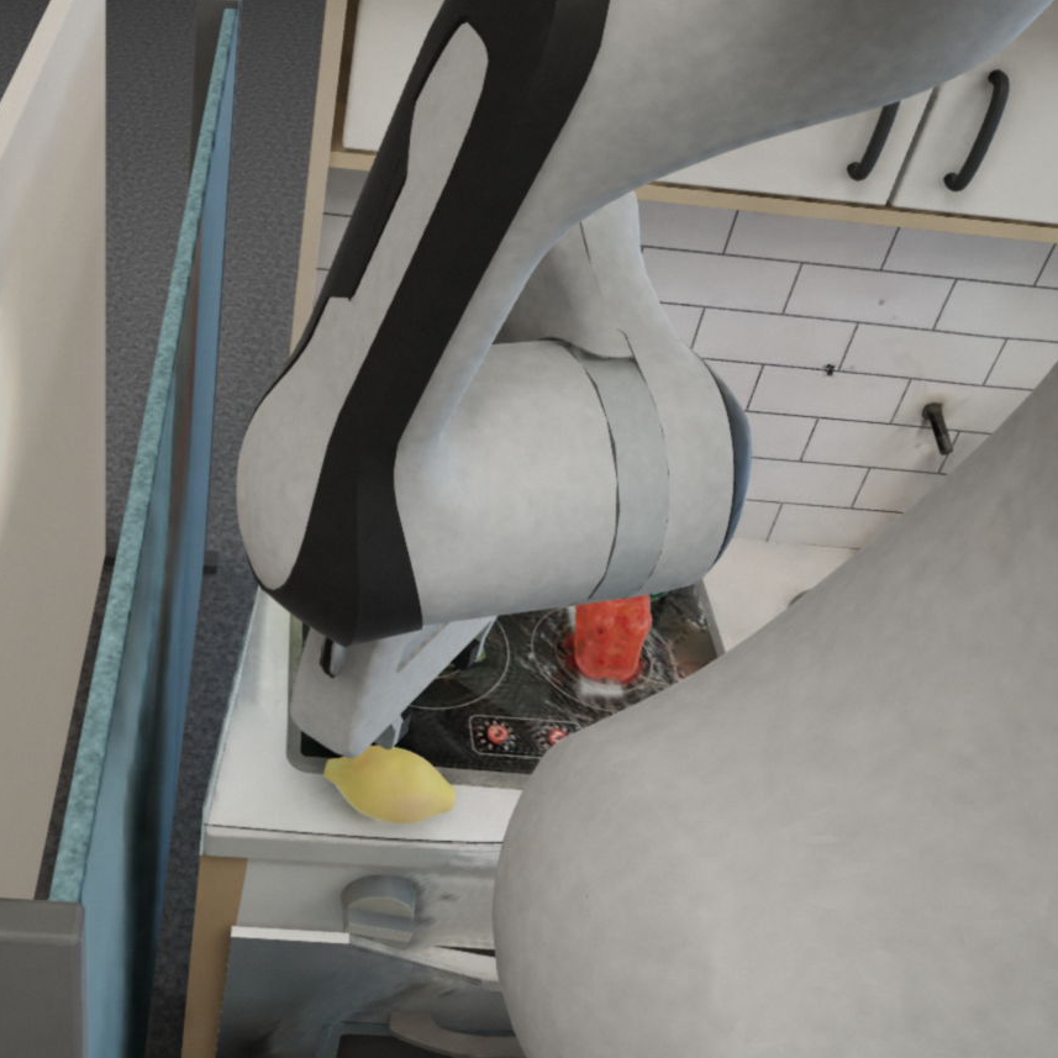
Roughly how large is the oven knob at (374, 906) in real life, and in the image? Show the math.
True size ≈ 4.1 cm
Opposite edges: (340, 905), (414, 909)
Size in the image = √((414 - 340)² + (909 - 905)²) = 74 px
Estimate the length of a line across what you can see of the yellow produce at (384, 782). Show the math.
True size ≈ 7.1 cm
Opposite edges: (324, 768), (454, 800)
Size in the image = √((454 - 324)² + (800 - 768)²) = 134 px
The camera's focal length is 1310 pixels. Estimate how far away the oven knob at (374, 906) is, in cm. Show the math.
Distance from the camera = focal length × true size / size in the image = 1310 × 4.1 / 74 = 72.6 cm
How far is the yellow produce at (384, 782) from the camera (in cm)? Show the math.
Distance from the camera = focal length × true size / size in the image = 1310 × 7.1 / 134 = 69.4 cm
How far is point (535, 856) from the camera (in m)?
0.272
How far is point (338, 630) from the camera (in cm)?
42.9
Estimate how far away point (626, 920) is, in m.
0.248
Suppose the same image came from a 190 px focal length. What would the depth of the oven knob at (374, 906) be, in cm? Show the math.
Distance from the camera = focal length × true size / size in the image = 190 × 4.1 / 74 = 10.5 cm
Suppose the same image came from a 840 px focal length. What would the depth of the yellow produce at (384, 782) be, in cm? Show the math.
Distance from the camera = focal length × true size / size in the image = 840 × 7.1 / 134 = 44.5 cm
